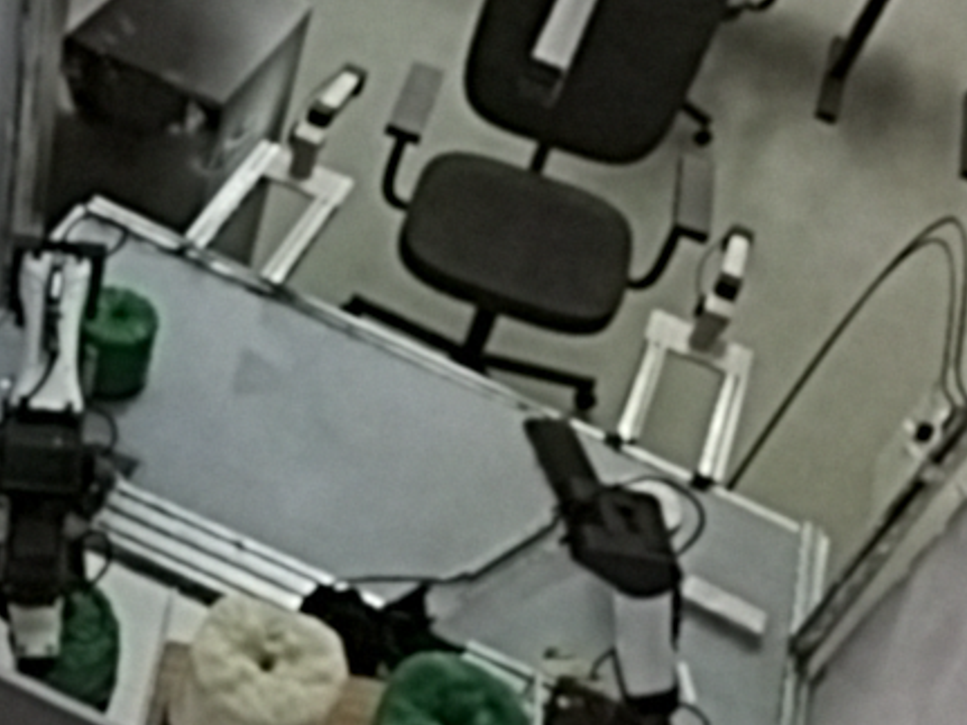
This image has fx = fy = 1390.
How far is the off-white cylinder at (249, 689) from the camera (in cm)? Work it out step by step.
Actual span: about 11.9 cm
Opposite edges: (184, 662), (331, 723)
Span in pixels = sqrt((331 - 184)^2 + (723 - 662)^2) = 159 px
Distance = focal length * actual span / span in pixels = 1390 * 11.9 / 159 = 104.0 cm
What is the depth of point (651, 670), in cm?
150.5
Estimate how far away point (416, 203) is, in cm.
284.7
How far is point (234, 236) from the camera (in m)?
2.935
